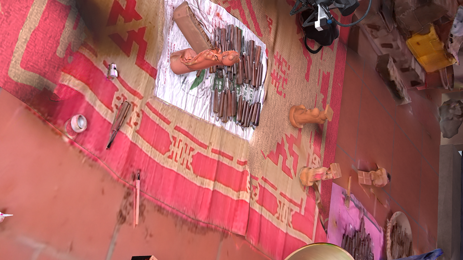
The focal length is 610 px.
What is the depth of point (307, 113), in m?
2.73
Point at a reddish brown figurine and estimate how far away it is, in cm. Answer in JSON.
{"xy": [190, 58], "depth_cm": 208.9}
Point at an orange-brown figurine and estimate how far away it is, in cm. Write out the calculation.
Position in the image: (297, 120)
Edge pixels: (289, 117), (333, 114)
Span in the image = √((333 − 289)² + (117 − 114)²) = 44 px
True span ≈ 19.6 cm
Distance = focal length × true span ÷ span in the image = 610 × 19.6 ÷ 44 = 271.7 cm
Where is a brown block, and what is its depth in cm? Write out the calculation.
Position in the image: (188, 17)
Edge pixels: (182, 34), (199, 24)
Span in the image = √((199 − 182)² + (34 − 24)²) = 20 px
True span ≈ 7.4 cm
Distance = focal length × true span ÷ span in the image = 610 × 7.4 ÷ 20 = 225.7 cm
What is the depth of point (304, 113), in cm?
274.6
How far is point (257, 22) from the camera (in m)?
2.64
